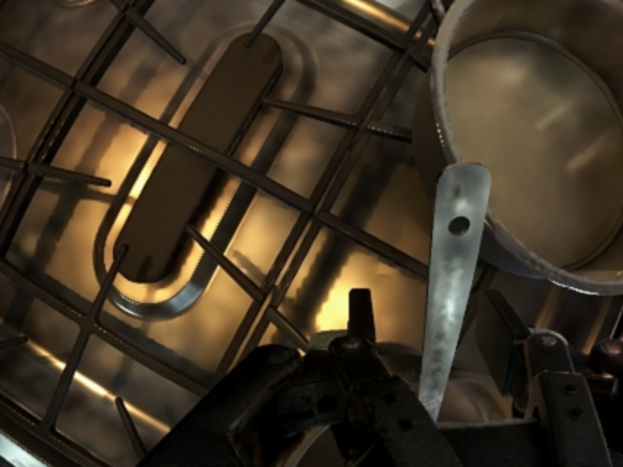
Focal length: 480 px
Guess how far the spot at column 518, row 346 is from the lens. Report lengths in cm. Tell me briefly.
12.6 centimetres.
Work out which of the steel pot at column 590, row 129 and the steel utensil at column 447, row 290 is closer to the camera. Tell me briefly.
It's the steel utensil.
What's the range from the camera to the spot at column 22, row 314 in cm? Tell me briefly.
Somewhere near 38.9 centimetres.
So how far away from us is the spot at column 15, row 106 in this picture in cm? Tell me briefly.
Looks like 40.7 centimetres.
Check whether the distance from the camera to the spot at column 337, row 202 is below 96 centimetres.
Yes.
